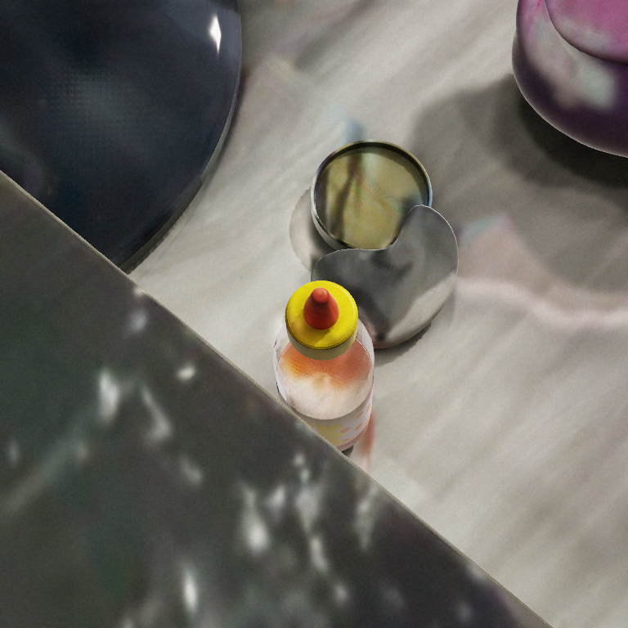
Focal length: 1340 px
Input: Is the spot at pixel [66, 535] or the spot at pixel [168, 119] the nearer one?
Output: The spot at pixel [66, 535] is closer to the camera.
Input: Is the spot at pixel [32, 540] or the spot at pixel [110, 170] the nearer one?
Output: The spot at pixel [32, 540] is closer to the camera.
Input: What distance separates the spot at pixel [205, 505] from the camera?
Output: About 0.504 m.
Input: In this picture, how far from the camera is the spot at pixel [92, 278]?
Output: About 0.536 m.
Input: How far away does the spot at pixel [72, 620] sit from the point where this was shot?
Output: It's about 0.490 m away.
